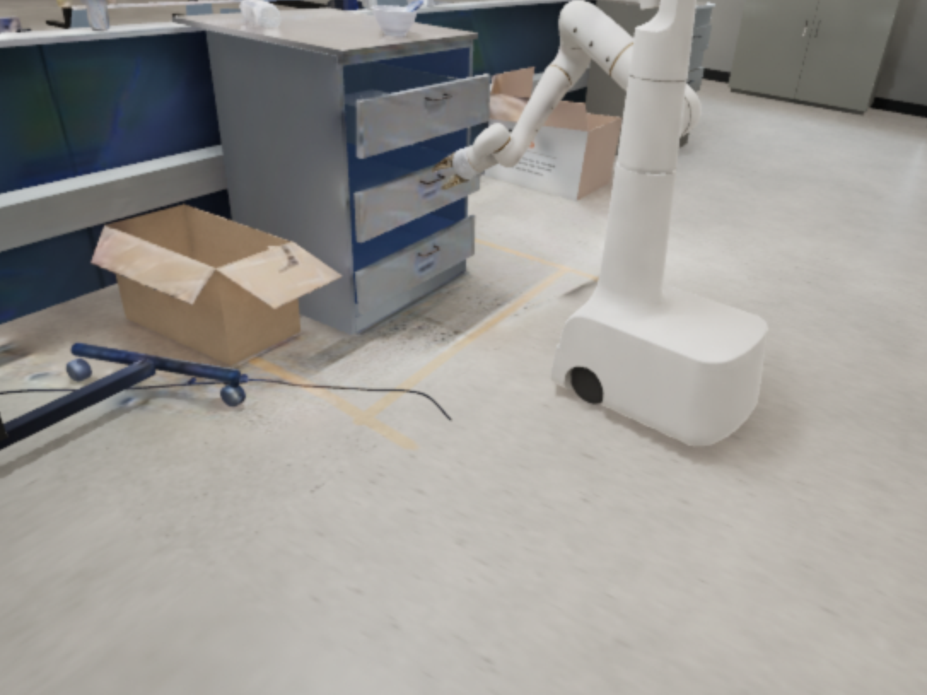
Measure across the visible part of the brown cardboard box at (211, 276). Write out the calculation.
Physical span ≈ 39.5 cm
Edge pixels: (182, 343), (235, 222)
Span in pixels = √((235 - 182)² + (343 - 222)²) = 132 px
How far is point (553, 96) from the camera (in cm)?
208.6
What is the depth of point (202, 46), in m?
2.20
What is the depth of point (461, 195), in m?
2.45
